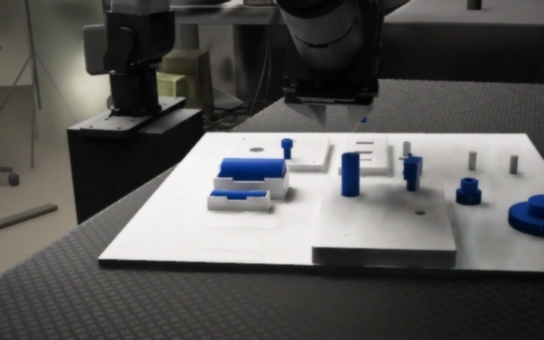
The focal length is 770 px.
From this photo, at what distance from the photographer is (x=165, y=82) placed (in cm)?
234.6

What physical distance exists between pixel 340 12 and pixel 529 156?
36.8 cm

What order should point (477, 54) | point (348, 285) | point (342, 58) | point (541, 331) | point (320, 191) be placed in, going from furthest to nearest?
1. point (477, 54)
2. point (320, 191)
3. point (342, 58)
4. point (348, 285)
5. point (541, 331)

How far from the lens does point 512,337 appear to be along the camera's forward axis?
477 mm

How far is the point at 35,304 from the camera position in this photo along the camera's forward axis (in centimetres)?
54.0

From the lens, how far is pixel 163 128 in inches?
40.08

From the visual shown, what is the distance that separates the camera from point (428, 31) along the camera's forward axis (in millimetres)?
2092

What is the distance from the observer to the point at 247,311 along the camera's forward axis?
52.0 cm

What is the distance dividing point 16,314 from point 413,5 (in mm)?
2233

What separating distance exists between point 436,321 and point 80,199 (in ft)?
2.22

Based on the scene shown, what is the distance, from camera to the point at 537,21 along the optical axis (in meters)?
2.06

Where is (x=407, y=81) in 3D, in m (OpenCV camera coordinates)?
(0.223, -0.146, 1.264)

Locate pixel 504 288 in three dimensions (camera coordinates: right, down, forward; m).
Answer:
(0.163, 0.083, 0.540)

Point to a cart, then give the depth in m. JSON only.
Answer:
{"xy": [249, 17], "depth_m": 2.007}

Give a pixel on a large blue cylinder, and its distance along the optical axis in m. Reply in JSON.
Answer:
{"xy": [251, 172], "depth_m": 0.713}

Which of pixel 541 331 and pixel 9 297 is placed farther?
pixel 9 297

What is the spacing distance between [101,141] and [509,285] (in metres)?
0.61

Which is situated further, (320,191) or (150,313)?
(320,191)

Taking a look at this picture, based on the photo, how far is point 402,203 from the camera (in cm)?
65.2
